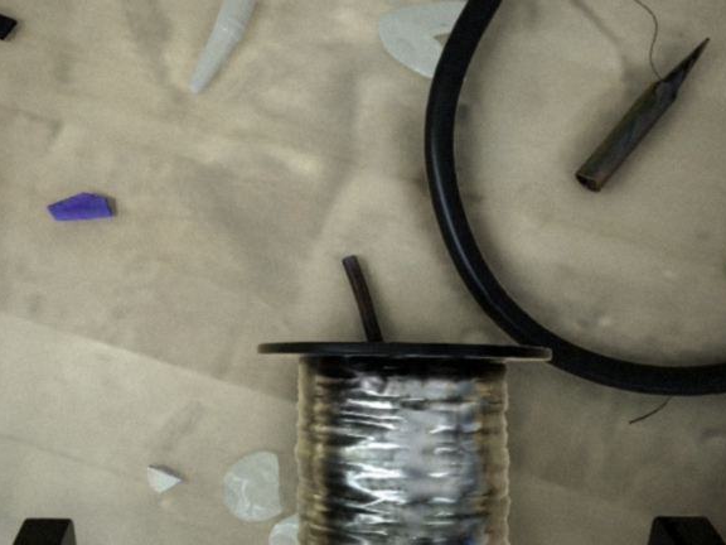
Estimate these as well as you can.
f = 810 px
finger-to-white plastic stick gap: 0.115 metres.
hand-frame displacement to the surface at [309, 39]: 0.007 metres to the left, 0.070 metres up, 0.085 metres forward.
